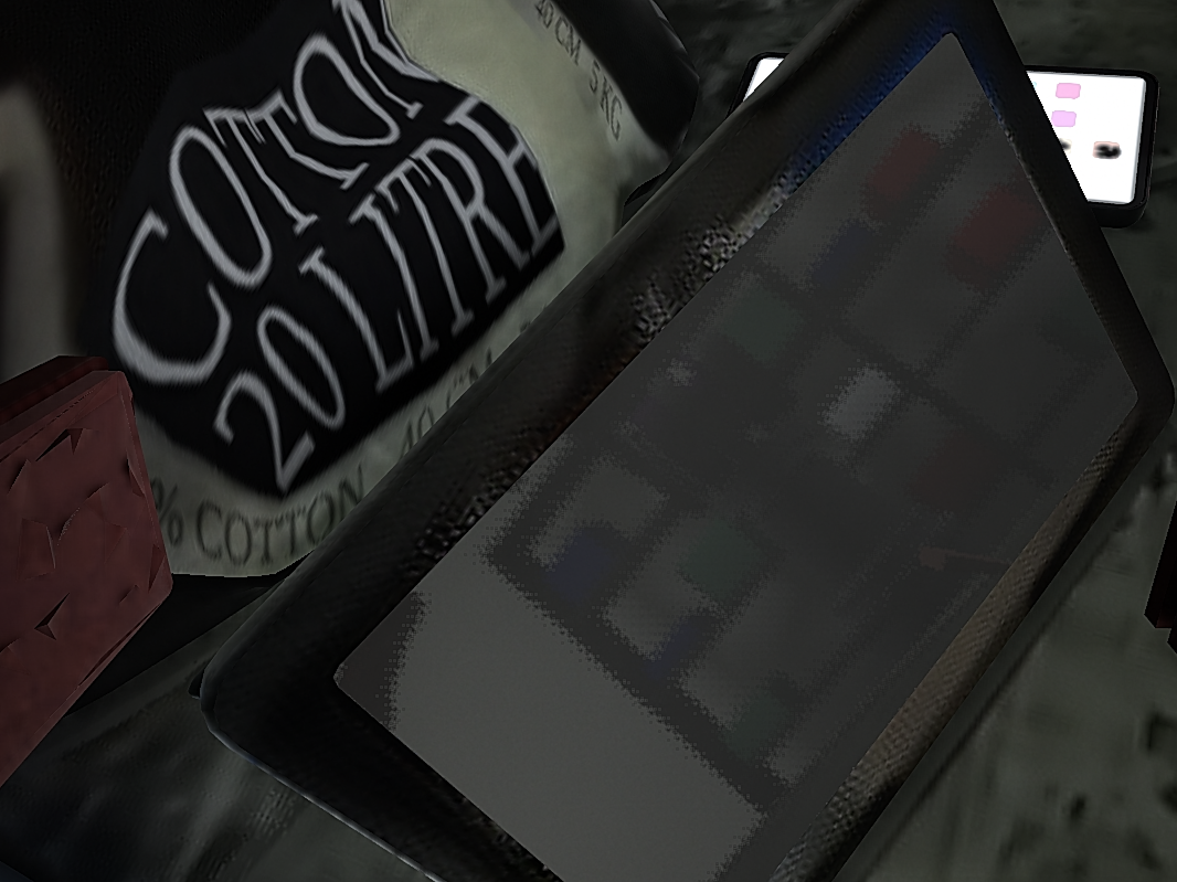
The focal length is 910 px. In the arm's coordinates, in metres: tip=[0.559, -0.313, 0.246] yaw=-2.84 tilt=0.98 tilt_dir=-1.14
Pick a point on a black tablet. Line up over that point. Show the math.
Black tablet: pixel (907, 469)
Where the gripper would land: (783, 833)
Offset right in the image ~ 0.039 m
Offset up in the image ~ 0.085 m
Image right, in the arm's axes = (cos(yaw), sin(yaw)) = (cos(-2.84), sin(-2.84)) = (-0.955, -0.297)
Image up, in the arm's axes = (-sin(yaw), cos(yaw)) = (0.297, -0.955)
Move = offset right * image right + offset up * image up = 0.039 * (-0.955, -0.297) + 0.085 * (0.297, -0.955) = (-0.012, -0.093) m
Target = tip + move = (0.559, -0.313) + (-0.012, -0.093) = (0.547, -0.406) m
Length of the move = sqrt((-0.012)**2 + (-0.093)**2) = 0.094 m
Already lined up (within 0.02 m)? 0.094 >= 0.02, so no
